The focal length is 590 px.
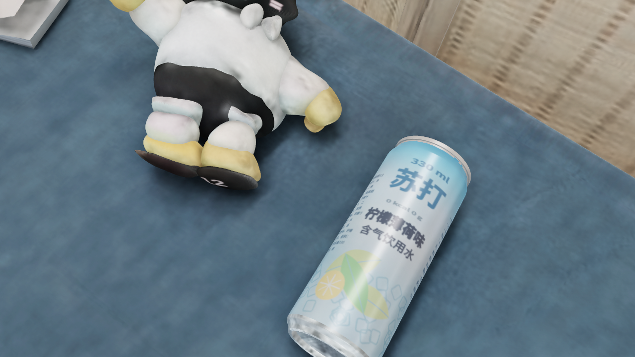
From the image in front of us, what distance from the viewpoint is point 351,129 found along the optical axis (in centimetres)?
43.3

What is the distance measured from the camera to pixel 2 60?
42.8 cm

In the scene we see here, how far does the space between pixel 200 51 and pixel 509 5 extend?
14.05 inches

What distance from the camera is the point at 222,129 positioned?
0.369 m

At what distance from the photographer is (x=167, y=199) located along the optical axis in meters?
0.394

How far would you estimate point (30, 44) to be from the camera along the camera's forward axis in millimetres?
430

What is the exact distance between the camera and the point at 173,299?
36.4 centimetres

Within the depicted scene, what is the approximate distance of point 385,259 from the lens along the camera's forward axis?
330 millimetres

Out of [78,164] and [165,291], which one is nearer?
[165,291]

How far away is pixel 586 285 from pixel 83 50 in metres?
0.395

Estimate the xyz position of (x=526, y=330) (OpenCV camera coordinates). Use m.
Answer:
(0.134, 0.098, 0.379)

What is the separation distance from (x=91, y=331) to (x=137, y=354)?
0.031 meters

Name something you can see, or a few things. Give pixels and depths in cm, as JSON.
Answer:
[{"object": "light blue drink can", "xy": [367, 253], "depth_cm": 33.1}]

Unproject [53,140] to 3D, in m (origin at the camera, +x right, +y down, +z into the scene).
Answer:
(-0.180, -0.026, 0.404)

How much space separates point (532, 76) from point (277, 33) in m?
0.370

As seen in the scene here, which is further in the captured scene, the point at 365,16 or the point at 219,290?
the point at 365,16

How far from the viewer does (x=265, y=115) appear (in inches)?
15.26
